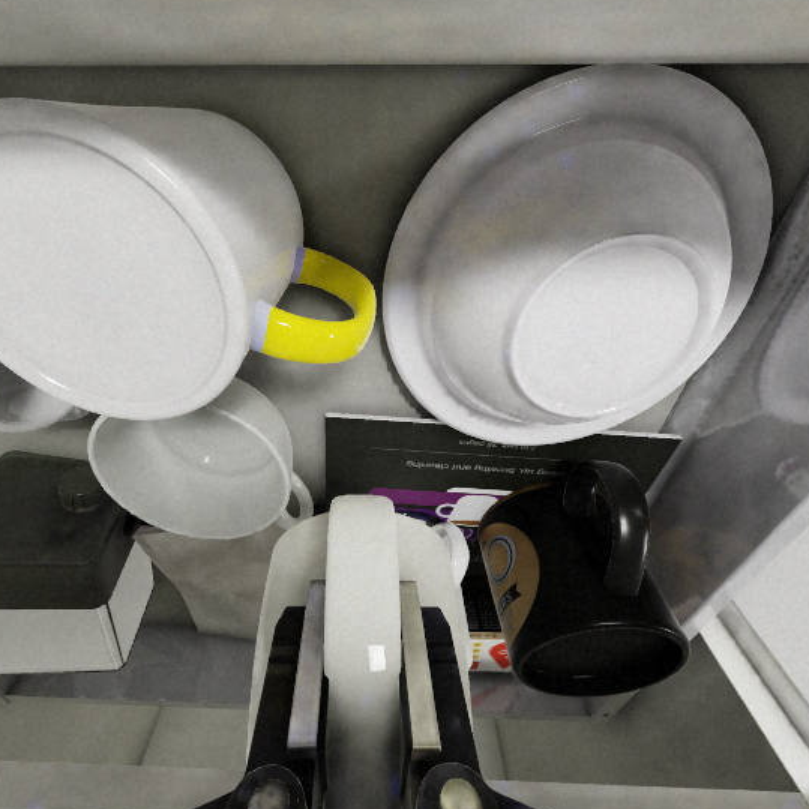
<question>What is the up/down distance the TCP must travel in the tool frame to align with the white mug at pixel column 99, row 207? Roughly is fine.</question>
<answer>Up: 9 cm</answer>
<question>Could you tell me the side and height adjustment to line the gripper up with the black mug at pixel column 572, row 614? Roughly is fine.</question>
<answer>Right: 10 cm; down: 8 cm</answer>
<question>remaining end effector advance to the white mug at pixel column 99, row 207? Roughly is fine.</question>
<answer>3 cm</answer>
